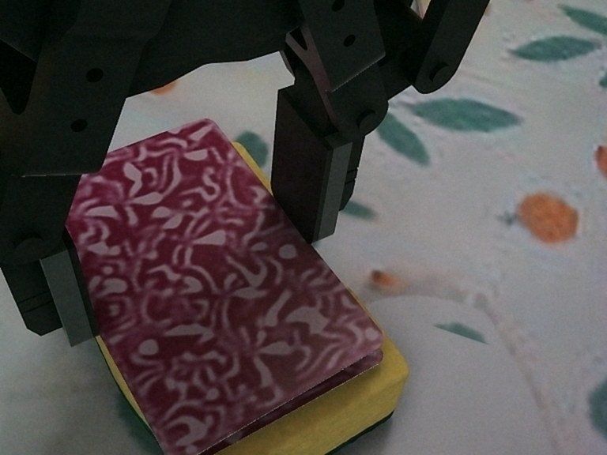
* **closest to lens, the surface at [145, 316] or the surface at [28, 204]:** the surface at [28, 204]
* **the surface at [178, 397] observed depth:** 0.157 m
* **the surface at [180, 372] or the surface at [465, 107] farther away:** the surface at [465, 107]
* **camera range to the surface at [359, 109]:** 0.149 m
